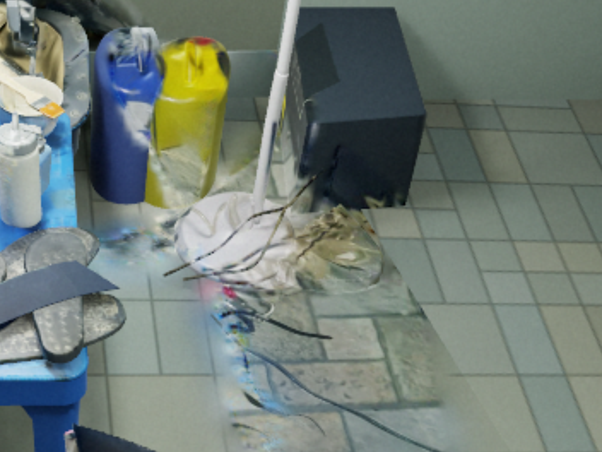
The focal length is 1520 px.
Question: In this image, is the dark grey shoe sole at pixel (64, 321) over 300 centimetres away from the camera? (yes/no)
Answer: no

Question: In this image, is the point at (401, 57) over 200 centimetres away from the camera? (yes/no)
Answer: yes

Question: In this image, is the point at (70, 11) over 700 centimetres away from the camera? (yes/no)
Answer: no

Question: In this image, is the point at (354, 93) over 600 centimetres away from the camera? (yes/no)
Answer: no

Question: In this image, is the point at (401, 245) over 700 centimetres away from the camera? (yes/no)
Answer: no

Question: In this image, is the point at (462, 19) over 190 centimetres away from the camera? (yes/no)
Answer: yes

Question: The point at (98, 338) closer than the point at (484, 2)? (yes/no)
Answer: yes

